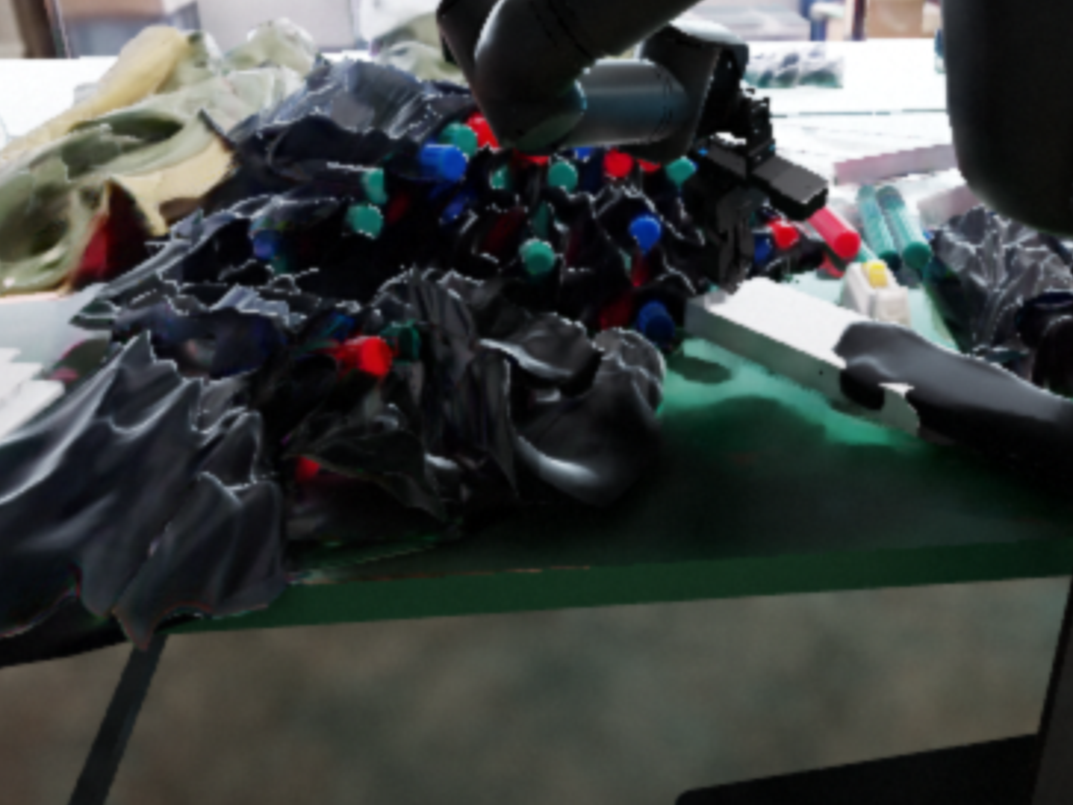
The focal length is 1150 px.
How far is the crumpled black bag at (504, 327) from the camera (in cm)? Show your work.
Real span ≈ 22.1 cm
Edge pixels: (400, 277), (598, 372)
Span in pixels = √((598 - 400)² + (372 - 277)²) = 220 px
Depth = focal length · real span / span in pixels = 1150 · 22.1 / 220 = 115.5 cm
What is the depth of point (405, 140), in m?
1.211
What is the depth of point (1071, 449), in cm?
102.1
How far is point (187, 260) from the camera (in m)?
1.211
